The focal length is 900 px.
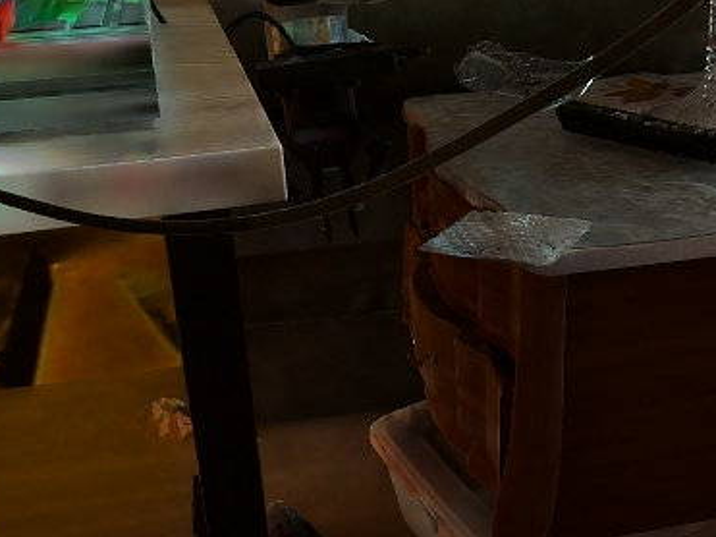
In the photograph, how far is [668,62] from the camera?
1.171 metres

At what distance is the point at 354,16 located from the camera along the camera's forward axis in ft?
3.637

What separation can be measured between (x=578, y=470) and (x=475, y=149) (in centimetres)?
33.3

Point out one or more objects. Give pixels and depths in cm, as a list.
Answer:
- square textured sheet [481,234]: 68.3 cm

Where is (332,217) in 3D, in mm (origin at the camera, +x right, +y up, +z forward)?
(-35, 74, 1294)

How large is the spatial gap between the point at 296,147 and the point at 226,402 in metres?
0.305

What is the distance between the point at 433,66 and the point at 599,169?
363 millimetres

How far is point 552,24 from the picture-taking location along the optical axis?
113.1 centimetres

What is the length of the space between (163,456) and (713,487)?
871 millimetres

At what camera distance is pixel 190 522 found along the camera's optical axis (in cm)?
126.4

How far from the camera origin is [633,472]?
0.780 meters

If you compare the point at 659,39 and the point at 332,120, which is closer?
the point at 332,120

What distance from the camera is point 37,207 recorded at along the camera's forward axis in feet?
0.958

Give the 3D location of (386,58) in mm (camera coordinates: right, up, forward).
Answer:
(28, 203, 865)

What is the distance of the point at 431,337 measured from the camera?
0.911 m

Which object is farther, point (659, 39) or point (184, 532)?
point (184, 532)

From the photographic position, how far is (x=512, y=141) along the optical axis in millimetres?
926
